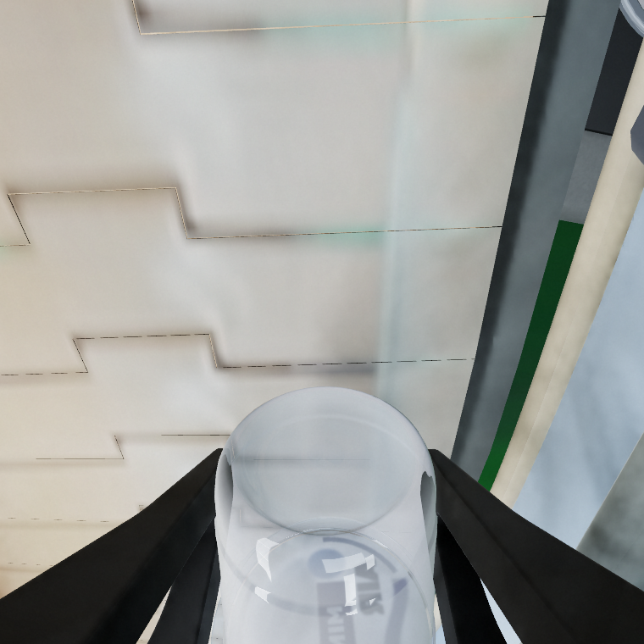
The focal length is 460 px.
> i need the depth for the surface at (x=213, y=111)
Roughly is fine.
9 centimeters
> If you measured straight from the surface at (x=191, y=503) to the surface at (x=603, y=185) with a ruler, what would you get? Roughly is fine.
10 centimeters
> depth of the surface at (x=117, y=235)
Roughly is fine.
10 centimeters
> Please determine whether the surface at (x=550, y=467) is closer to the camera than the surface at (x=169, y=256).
nope
